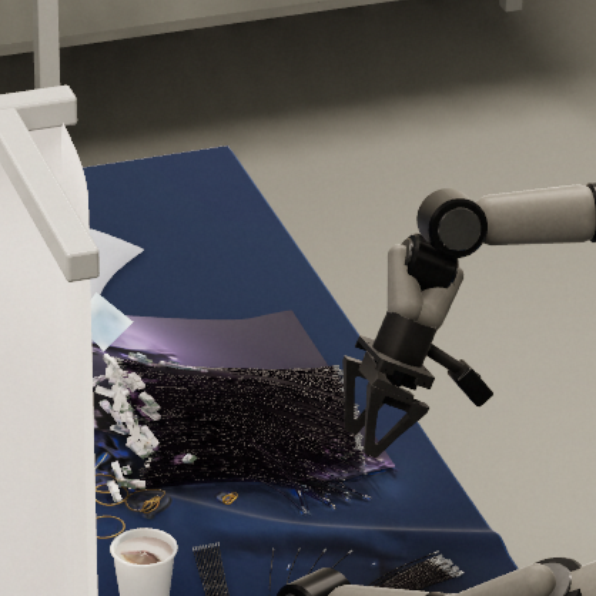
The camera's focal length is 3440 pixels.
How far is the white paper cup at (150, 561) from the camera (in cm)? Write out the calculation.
Actual span ≈ 6.4 cm
Edge pixels: (114, 561), (173, 561)
Span in pixels = 173 - 114 = 59 px
Depth = focal length * actual span / span in pixels = 3440 * 6.4 / 59 = 373.2 cm
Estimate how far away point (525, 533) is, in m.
5.196
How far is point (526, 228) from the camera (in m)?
3.598
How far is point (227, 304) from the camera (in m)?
4.306
